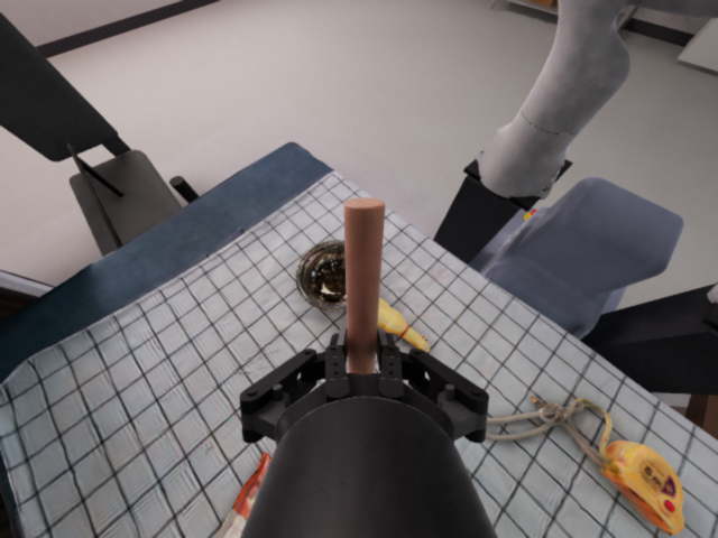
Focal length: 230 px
fingers to the yellow orange tape measure how far
Use m. Leave out the unit.
0.414
For the fingers to point straight at the rope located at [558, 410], how much horizontal and vertical travel is needed? Use m.
right: 0.281; down: 0.152
How far back from the lens is the rope? Use m. Leave out the unit.
0.330
